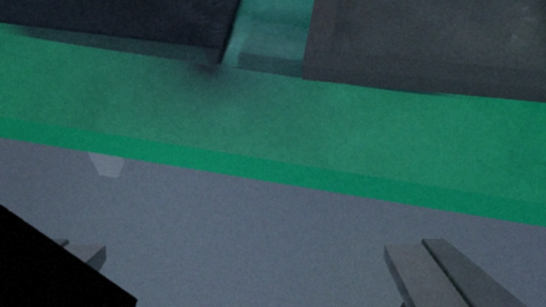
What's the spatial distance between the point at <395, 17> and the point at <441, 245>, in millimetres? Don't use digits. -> Three hundred eighty-seven millimetres.
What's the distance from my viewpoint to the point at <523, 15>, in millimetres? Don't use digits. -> Four hundred seventy-two millimetres.
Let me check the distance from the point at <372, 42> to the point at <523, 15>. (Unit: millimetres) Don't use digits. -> One hundred twenty-four millimetres.
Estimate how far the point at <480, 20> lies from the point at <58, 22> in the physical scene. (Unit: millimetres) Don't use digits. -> Three hundred thirty-one millimetres.
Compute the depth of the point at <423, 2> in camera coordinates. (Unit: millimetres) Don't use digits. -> Four hundred eighty-three millimetres.
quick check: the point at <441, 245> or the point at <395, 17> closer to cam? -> The point at <441, 245>.
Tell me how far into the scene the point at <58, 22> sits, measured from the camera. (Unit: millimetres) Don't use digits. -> Four hundred eighty-five millimetres.
